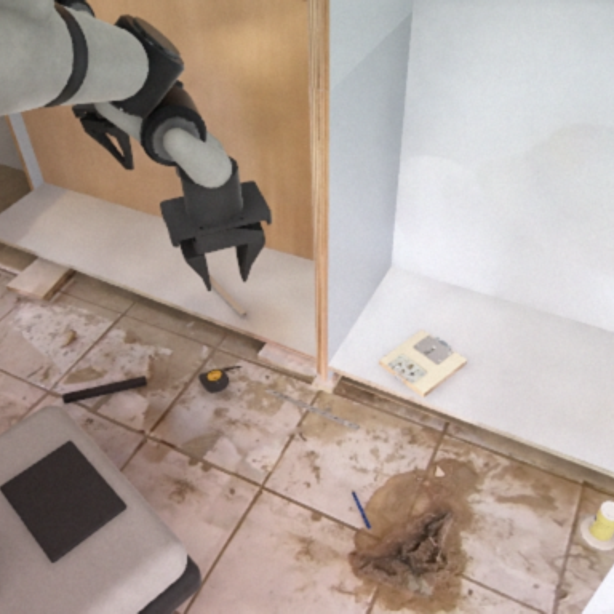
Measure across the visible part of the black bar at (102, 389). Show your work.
Actual size ≈ 20.2 cm
Edge pixels: (62, 399), (146, 380)
Size in pixels = √((146 − 62)² + (399 − 380)²) = 86 px
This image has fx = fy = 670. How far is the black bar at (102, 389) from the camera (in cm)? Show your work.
Depth = focal length × actual size ÷ size in pixels = 670 × 20.2 ÷ 86 = 157.4 cm
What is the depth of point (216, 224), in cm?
65.1
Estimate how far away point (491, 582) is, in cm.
125.5
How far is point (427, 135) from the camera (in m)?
1.51
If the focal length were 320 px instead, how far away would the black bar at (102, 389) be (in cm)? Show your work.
Depth = focal length × actual size ÷ size in pixels = 320 × 20.2 ÷ 86 = 75.2 cm
